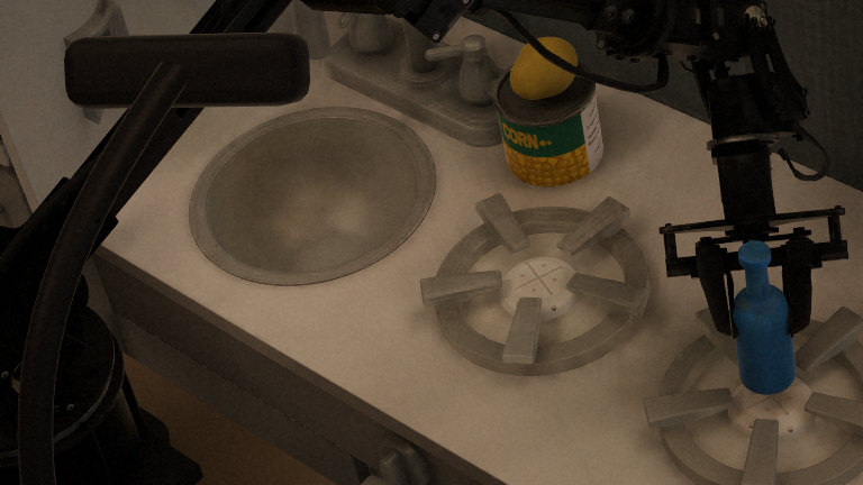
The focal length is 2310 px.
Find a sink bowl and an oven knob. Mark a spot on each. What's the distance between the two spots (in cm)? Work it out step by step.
Sink bowl: pixel (312, 227), depth: about 155.4 cm
Oven knob: pixel (409, 467), depth: about 138.5 cm
Difference across the image: about 16.0 cm
Depth difference = 155.4 - 138.5 = 16.9 cm
Total distance = sqrt(difference across the image^2 + depth difference^2) = sqrt(16.0^2 + 16.9^2) = 23.3 cm
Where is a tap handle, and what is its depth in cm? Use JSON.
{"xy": [487, 71], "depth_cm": 148.9}
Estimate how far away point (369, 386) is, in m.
1.371
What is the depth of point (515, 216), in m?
1.436
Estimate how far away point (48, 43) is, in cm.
144.1
